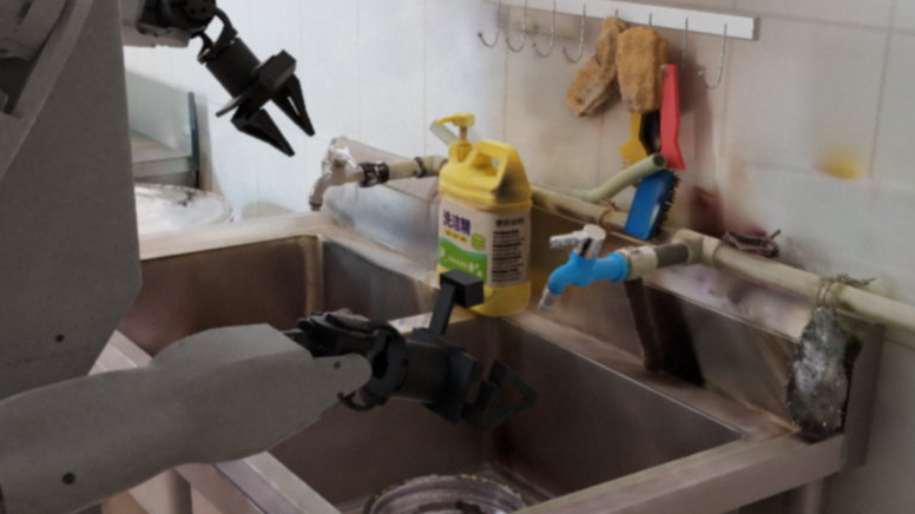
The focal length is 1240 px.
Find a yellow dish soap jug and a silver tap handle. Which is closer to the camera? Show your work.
Yellow dish soap jug: at (472, 206), depth ≈ 157.9 cm
Silver tap handle: at (590, 249), depth ≈ 124.5 cm
Compare the depths: 124.5 < 157.9
Answer: silver tap handle
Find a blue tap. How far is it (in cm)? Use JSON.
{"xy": [604, 268], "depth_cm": 128.0}
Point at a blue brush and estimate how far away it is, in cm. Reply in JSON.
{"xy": [644, 199], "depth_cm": 142.1}
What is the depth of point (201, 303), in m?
1.955
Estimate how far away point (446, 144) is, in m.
1.764
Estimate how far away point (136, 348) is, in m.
1.507
